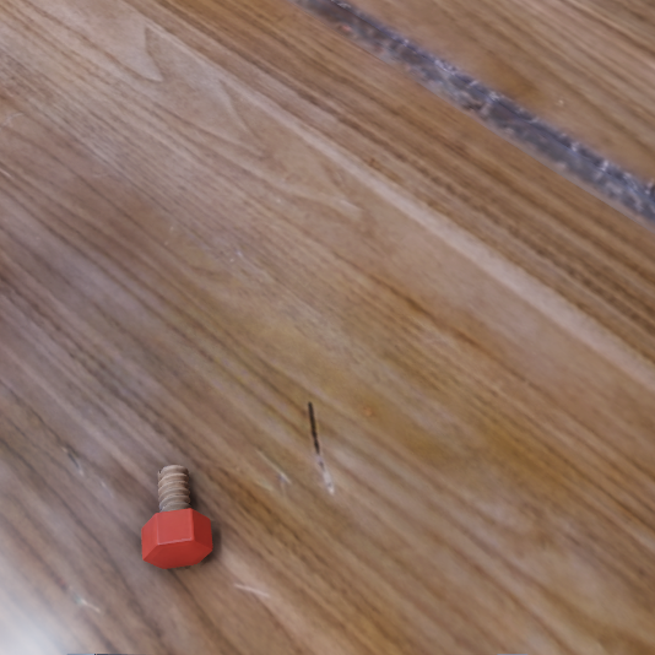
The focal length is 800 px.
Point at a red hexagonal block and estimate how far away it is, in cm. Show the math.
Position in the image: (169, 531)
Edges: (169, 465), (179, 566)
Apparent span = sqrt((179 - 169)^2 + (566 - 465)^2) = 101 px
Actual span ≈ 3.7 cm
Distance = focal length * actual span / apparent span = 800 * 3.7 / 101 = 29.3 cm
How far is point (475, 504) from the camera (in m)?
0.324
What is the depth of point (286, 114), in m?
0.418
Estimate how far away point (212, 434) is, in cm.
33.3
